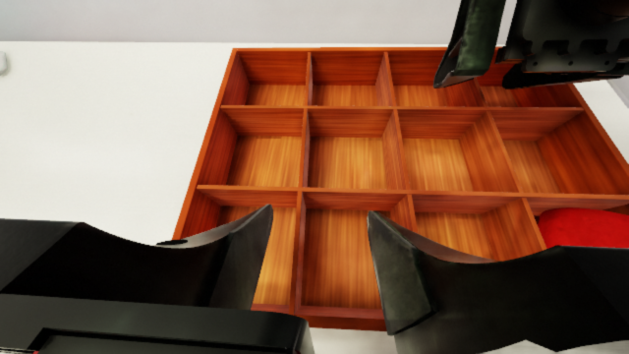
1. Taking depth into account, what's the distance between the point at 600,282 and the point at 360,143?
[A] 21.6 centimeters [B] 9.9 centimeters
[A] 21.6 centimeters
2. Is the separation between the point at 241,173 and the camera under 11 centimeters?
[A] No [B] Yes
[A] No
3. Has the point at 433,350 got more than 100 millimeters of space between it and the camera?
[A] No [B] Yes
[A] No
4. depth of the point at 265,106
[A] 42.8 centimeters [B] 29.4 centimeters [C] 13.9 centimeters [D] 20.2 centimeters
[D] 20.2 centimeters
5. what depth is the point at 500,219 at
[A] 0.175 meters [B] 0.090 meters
[A] 0.175 meters
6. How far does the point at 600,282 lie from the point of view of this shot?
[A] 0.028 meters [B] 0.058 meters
[A] 0.028 meters
